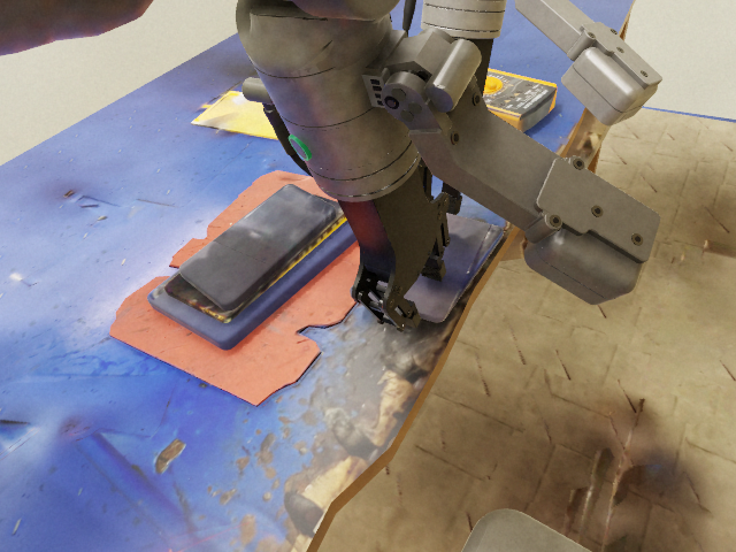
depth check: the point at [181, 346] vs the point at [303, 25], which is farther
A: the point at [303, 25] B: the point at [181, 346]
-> B
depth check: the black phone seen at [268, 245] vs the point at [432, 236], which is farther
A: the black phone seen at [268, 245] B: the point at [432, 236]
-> A
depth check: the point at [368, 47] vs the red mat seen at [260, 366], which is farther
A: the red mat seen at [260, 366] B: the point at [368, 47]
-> A
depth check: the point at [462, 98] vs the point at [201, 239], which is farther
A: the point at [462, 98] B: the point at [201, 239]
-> B
